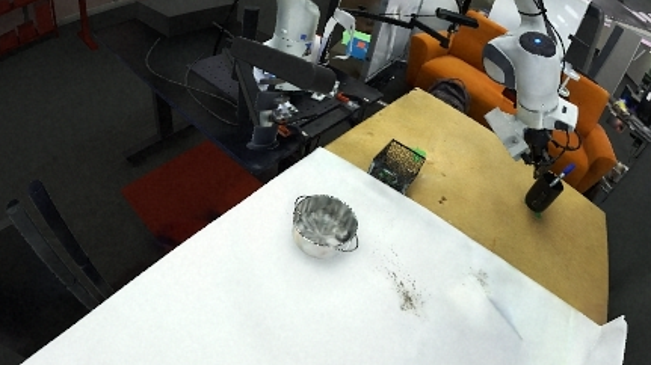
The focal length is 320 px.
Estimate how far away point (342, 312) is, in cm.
51.6
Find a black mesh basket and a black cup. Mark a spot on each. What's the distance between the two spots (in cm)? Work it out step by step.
Black mesh basket: at (382, 159), depth ≈ 83.6 cm
Black cup: at (538, 204), depth ≈ 78.0 cm
Difference in the image plane ≈ 45.4 cm
Depth difference = 83.6 − 78.0 = 5.6 cm
Total distance = √(difference in the image plane² + depth difference²) = √(45.4² + 5.6²) = 45.7 cm
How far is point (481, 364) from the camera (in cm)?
48.4
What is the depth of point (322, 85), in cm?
30.5
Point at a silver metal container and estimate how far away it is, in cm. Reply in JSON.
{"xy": [317, 234], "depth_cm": 62.2}
